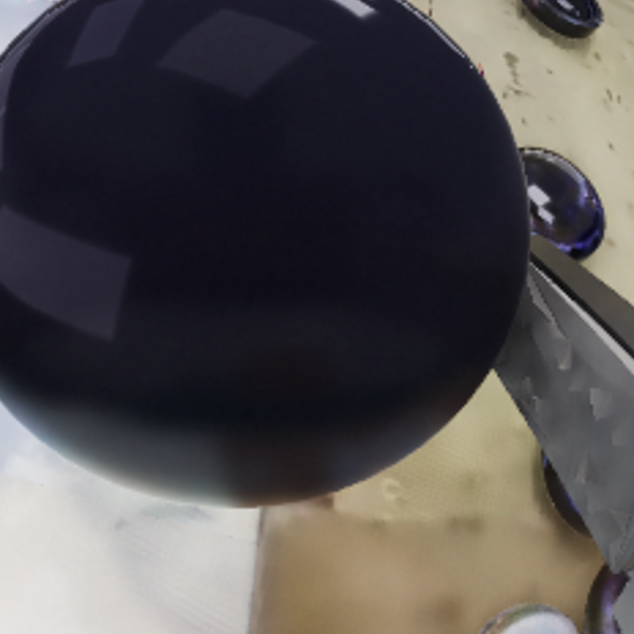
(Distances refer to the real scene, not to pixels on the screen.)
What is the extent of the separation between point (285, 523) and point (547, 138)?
24.2 cm

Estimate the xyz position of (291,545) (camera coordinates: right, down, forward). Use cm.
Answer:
(-0.8, 7.8, 19.4)

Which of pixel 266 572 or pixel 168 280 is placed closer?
pixel 168 280

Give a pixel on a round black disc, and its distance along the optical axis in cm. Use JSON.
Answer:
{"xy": [195, 299], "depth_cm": 4.9}

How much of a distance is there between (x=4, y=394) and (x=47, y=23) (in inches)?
1.50

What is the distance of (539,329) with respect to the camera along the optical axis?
0.196 feet

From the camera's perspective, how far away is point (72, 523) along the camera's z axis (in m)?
0.181

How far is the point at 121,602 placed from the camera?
0.175 meters

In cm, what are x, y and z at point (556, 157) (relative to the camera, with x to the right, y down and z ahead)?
(11.9, -7.7, 27.1)

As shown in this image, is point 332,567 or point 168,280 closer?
point 168,280

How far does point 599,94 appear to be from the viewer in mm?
334

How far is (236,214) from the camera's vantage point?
1.83 inches

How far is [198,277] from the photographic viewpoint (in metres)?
0.048

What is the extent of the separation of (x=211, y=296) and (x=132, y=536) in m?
0.163

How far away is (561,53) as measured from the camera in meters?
0.343

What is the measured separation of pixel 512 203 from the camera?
0.054m

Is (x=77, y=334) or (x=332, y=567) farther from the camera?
(x=332, y=567)
